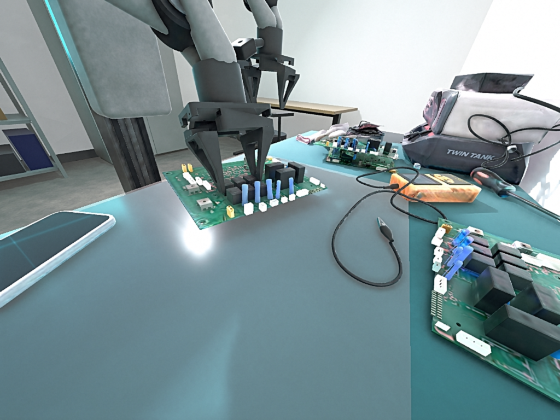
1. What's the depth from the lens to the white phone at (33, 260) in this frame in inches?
6.9
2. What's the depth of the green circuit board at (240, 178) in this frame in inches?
10.9
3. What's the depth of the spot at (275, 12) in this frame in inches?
15.8
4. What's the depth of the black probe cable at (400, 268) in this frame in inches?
8.1
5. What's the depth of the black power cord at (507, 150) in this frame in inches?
15.1
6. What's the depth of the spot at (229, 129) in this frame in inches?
9.0
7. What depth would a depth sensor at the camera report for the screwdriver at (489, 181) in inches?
15.7
